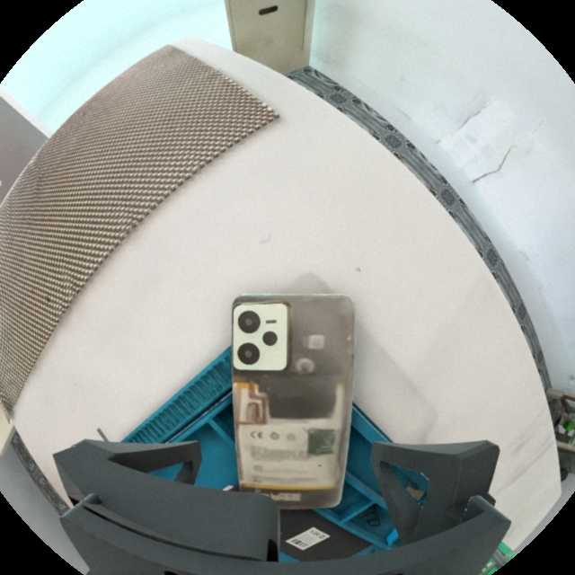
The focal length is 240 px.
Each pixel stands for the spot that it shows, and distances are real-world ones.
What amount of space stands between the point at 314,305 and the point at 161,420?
0.487 ft

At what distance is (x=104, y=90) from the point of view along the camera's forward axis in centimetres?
19.8

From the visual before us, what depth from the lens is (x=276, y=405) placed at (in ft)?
0.45

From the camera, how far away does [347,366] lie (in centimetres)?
13.8

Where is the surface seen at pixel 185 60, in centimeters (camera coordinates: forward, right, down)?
(20.0, -13.5, -29.9)

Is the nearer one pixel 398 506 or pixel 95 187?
pixel 398 506

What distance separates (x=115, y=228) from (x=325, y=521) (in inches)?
12.50

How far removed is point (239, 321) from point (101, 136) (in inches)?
10.98

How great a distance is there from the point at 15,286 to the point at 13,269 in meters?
0.03

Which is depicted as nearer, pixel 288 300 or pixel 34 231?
pixel 288 300

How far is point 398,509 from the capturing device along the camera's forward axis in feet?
0.23

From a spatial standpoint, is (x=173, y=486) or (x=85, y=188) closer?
(x=173, y=486)

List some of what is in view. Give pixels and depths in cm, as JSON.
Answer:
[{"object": "brown woven placemat", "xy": [64, 181], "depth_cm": 17.9}, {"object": "translucent grey phone", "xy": [293, 358], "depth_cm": 13.9}]

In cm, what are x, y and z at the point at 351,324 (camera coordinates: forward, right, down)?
(14.0, 3.8, 2.2)

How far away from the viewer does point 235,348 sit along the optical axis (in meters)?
0.14

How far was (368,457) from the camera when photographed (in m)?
0.15

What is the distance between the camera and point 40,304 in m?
0.16

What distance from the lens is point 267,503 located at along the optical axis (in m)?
0.04
